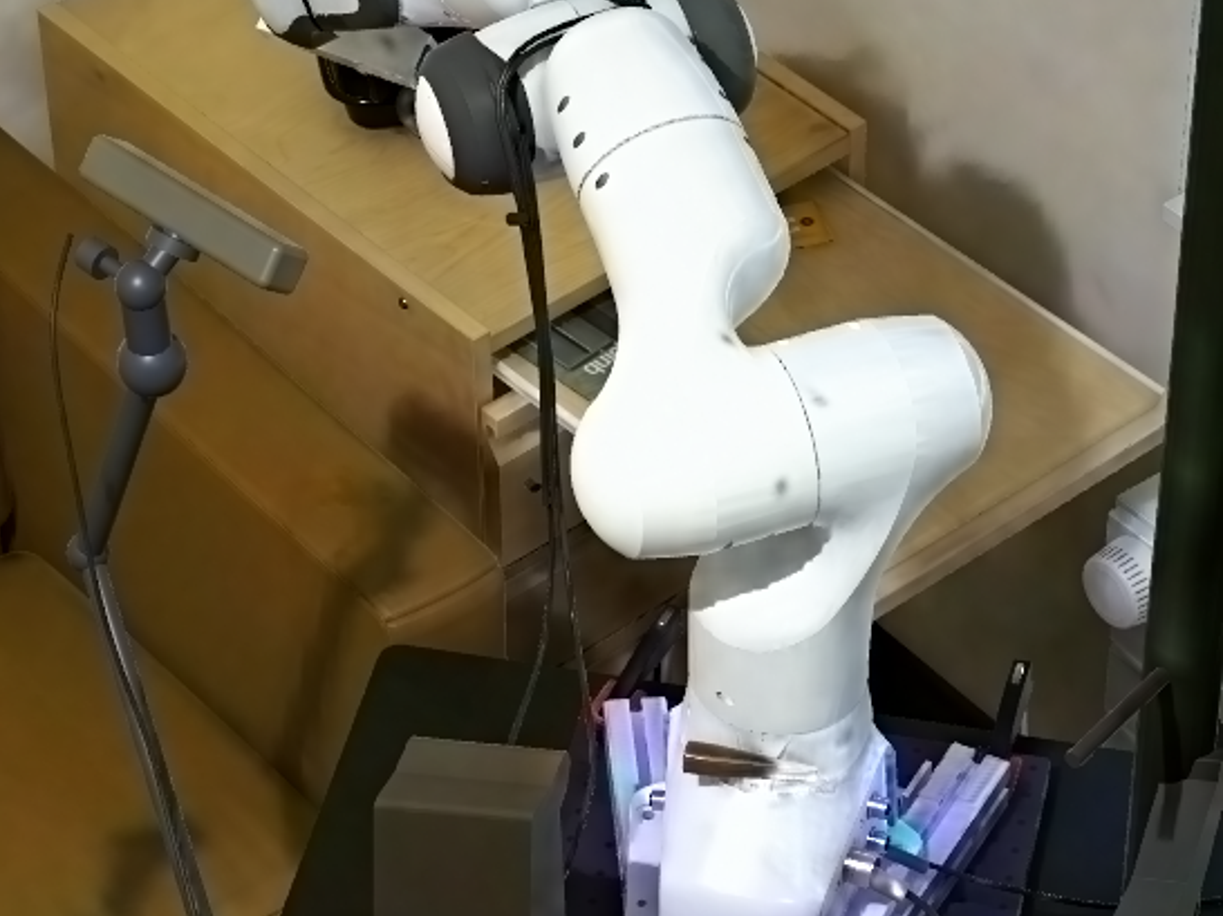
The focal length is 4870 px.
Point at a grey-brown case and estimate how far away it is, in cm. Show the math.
Pixel: (482, 838)
Edge pixels: (374, 883), (564, 887)
Size in the image = sqrt((564 - 374)^2 + (887 - 883)^2) = 190 px
True size: about 11.4 cm
Depth = focal length * true size / size in the image = 4870 * 11.4 / 190 = 292.2 cm
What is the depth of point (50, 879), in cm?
356.3
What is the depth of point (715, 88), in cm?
294.7
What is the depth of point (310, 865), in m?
3.18
